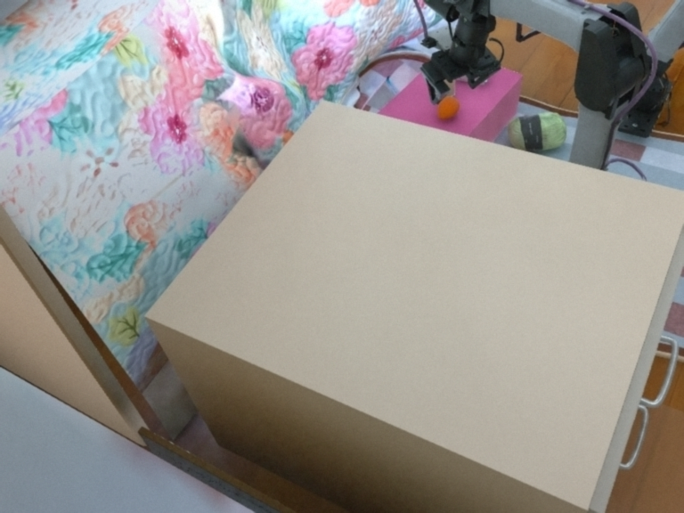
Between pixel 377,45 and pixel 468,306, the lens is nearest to pixel 468,306.
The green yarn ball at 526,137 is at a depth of 151.7 cm.
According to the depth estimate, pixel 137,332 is 104.3 cm from the camera.
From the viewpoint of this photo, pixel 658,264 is 86.1 cm away.
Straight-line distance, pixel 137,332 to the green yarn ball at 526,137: 91.3 cm.
